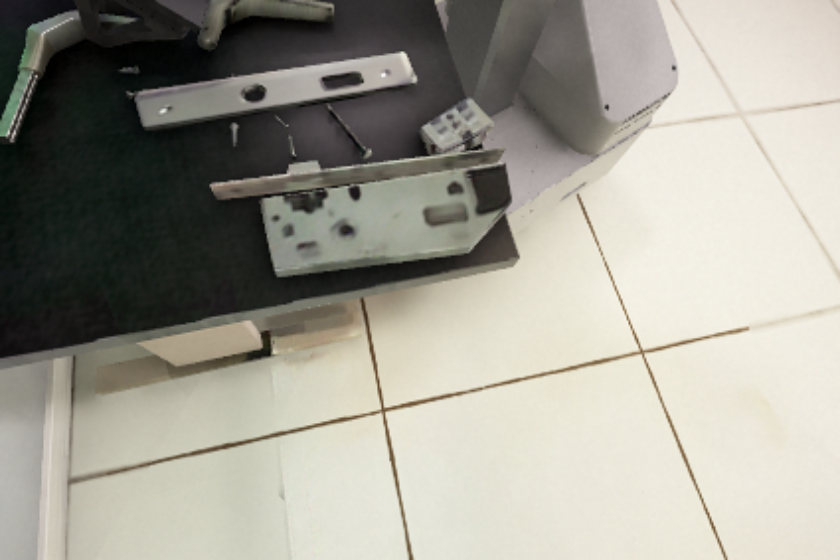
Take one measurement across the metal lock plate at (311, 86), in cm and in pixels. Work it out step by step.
Real size ≈ 18.4 cm
Edge pixels: (138, 112), (410, 66)
Size in the image = √((410 - 138)² + (112 - 66)²) = 276 px
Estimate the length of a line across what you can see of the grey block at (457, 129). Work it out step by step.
Real size ≈ 4.9 cm
Edge pixels: (427, 149), (486, 112)
Size in the image = √((486 - 427)² + (149 - 112)²) = 70 px
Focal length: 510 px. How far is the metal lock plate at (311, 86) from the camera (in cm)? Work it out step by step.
Depth = focal length · real size / size in the image = 510 · 18.4 / 276 = 34.0 cm
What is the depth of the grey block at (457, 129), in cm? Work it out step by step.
Depth = focal length · real size / size in the image = 510 · 4.9 / 70 = 35.7 cm
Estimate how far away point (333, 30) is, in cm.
38.5
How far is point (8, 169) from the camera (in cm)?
31.0
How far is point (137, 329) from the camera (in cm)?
27.6
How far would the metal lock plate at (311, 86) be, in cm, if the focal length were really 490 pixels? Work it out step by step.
Depth = focal length · real size / size in the image = 490 · 18.4 / 276 = 32.7 cm
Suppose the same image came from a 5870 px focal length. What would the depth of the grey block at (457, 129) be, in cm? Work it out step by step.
Depth = focal length · real size / size in the image = 5870 · 4.9 / 70 = 410.9 cm
